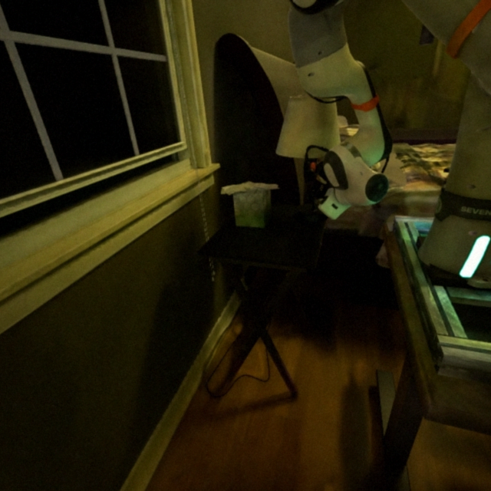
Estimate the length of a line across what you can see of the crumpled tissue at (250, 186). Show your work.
Actual size ≈ 17.9 cm
Edge pixels: (221, 190), (270, 184)
Size in pixels = √((270 - 221)² + (190 - 184)²) = 49 px
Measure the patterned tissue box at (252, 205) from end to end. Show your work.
Actual size ≈ 13.4 cm
Edge pixels: (252, 190), (252, 226)
Size in pixels = 226 - 190 = 36 px
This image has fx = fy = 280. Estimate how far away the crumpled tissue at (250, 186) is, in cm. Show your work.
Distance = focal length · actual size / size in pixels = 280 · 17.9 / 49 = 102.3 cm
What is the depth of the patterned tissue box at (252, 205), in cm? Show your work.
Distance = focal length · actual size / size in pixels = 280 · 13.4 / 36 = 104.2 cm
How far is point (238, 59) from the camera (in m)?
1.132
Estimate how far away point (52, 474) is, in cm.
60.4
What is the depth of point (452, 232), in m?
0.496
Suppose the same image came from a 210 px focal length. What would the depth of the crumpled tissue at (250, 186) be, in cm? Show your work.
Distance = focal length · actual size / size in pixels = 210 · 17.9 / 49 = 76.7 cm
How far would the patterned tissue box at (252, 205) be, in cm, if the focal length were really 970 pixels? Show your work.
Distance = focal length · actual size / size in pixels = 970 · 13.4 / 36 = 361.1 cm
